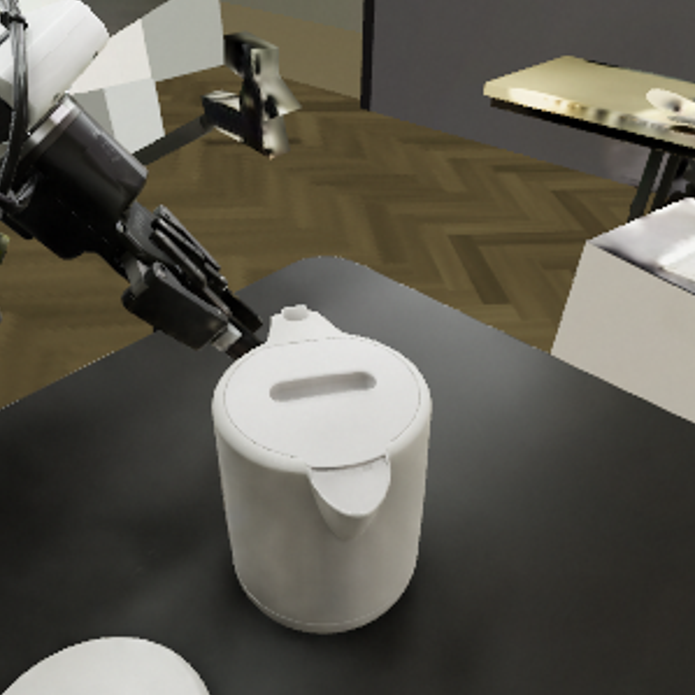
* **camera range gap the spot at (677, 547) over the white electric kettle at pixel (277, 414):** 118 mm
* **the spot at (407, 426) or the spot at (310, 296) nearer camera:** The spot at (407, 426)
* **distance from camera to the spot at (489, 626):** 378 mm
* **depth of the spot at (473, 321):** 669 mm
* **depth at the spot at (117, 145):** 358 mm
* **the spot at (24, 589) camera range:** 401 mm
